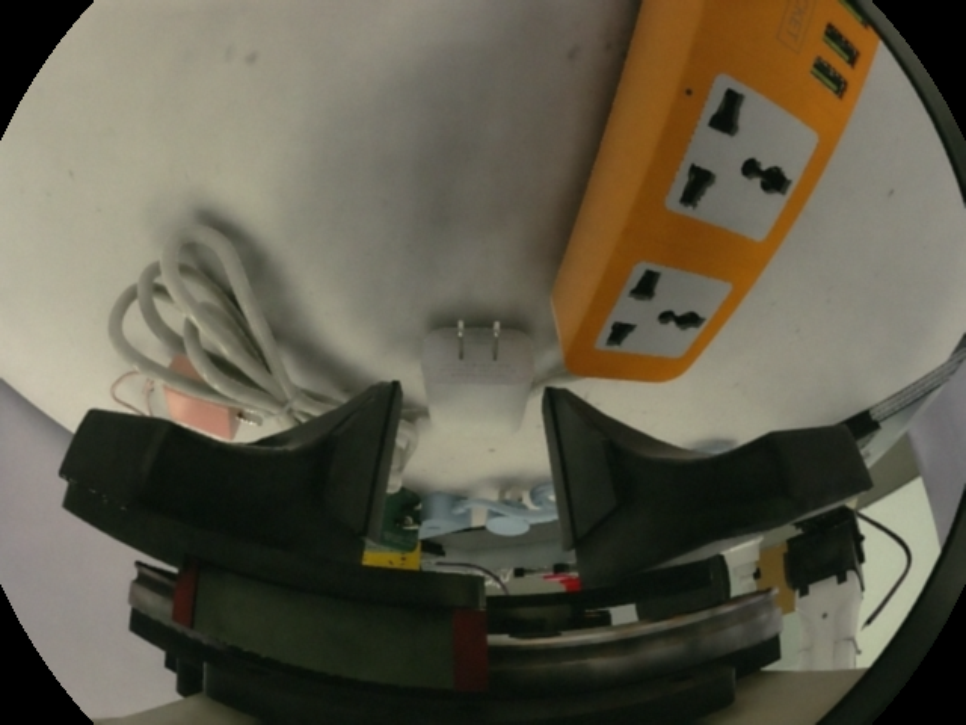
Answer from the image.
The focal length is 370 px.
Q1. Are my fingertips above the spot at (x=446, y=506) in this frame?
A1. yes

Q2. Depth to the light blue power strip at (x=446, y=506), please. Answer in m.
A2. about 0.303 metres

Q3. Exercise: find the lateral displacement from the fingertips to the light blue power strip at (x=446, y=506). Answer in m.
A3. 0.028 metres to the left

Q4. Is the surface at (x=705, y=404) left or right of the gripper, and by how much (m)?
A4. 0.144 metres to the right

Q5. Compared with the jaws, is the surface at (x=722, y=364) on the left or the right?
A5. right

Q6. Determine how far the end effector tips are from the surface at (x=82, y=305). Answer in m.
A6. about 0.244 metres

